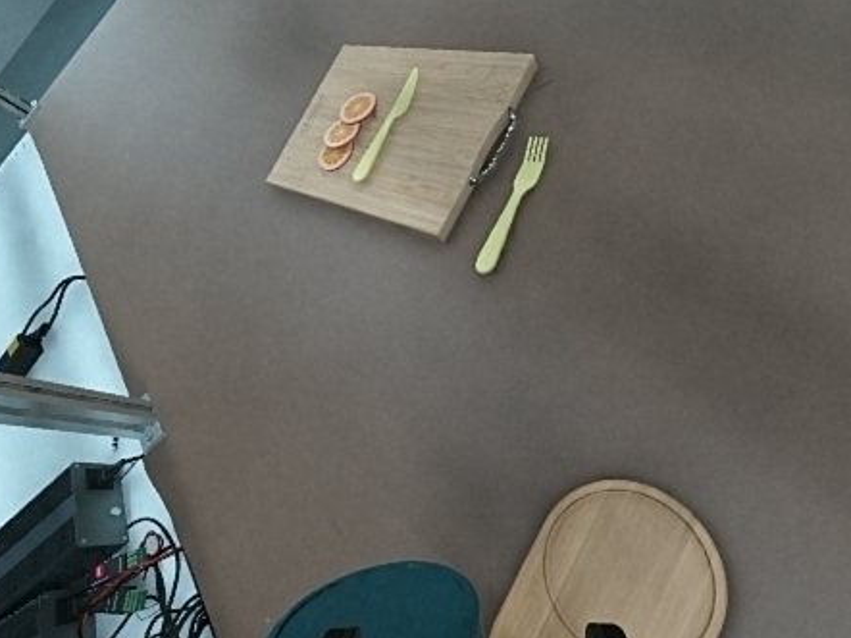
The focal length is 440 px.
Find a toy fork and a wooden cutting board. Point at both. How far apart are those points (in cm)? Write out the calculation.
Toy fork: at (493, 247), depth ≈ 45.5 cm
Wooden cutting board: at (457, 135), depth ≈ 50.6 cm
Difference across the image ≈ 14.8 cm
Depth difference = 50.6 - 45.5 = 5.1 cm
Straight-line distance = √(difference across the image² + depth difference²) = √(14.8² + 5.1²) = 15.7 cm
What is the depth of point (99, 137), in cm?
96.5
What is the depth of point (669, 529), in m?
0.324
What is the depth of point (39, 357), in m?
0.819
